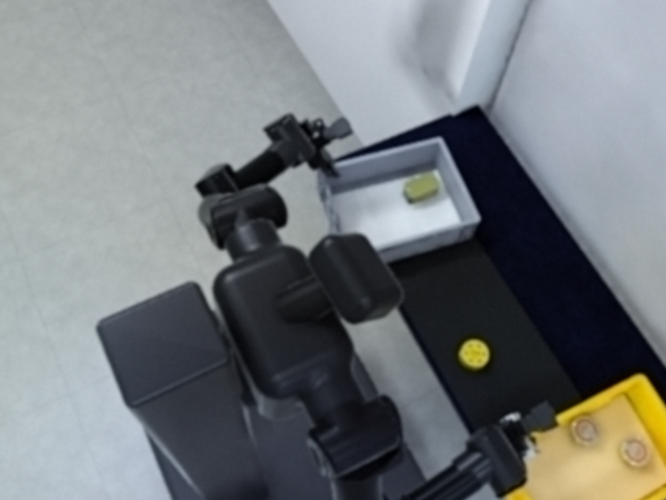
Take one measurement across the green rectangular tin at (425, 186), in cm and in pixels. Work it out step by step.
Real size ≈ 11.6 cm
Endpoints: (403, 196), (439, 181)
Size in pixels = sqrt((439 - 403)^2 + (196 - 181)^2) = 39 px
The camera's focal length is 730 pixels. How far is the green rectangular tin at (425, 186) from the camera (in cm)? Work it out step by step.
Distance = focal length * real size / size in pixels = 730 * 11.6 / 39 = 217.1 cm
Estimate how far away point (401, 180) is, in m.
2.221
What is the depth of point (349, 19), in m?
2.785
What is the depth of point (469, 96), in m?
2.320
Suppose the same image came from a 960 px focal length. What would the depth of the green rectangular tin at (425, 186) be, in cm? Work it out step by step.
Distance = focal length * real size / size in pixels = 960 * 11.6 / 39 = 285.5 cm
